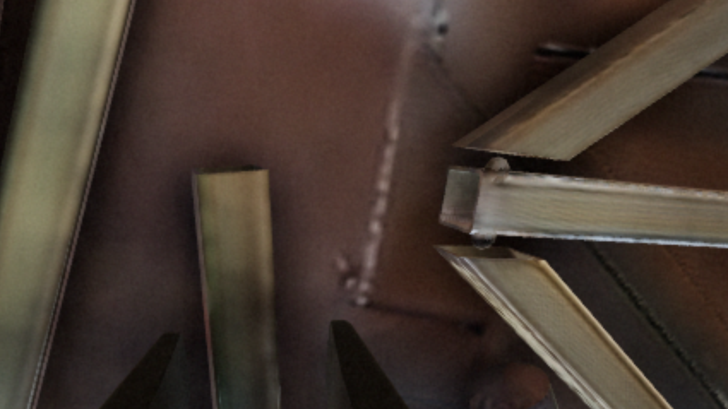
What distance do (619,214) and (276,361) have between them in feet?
0.247

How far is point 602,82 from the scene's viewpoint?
0.108 m

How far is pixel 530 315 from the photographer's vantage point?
111mm

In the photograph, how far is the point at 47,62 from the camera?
70mm

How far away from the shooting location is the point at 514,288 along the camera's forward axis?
0.355 ft

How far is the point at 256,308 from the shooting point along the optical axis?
87 mm

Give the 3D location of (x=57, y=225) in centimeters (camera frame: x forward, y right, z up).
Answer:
(7.2, -4.7, -0.3)

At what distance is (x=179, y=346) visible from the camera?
0.079 m

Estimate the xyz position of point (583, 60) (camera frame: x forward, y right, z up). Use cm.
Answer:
(11.8, 4.2, 2.8)

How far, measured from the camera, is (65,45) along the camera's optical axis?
7.0cm

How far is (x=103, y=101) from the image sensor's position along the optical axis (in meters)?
0.073

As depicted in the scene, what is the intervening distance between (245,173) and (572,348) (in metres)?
0.080

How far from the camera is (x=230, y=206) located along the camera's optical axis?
0.083 m

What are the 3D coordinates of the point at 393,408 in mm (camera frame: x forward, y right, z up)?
(60, 3, -24)

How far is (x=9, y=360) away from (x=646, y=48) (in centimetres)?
12.5

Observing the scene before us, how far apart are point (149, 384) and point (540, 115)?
8.2cm
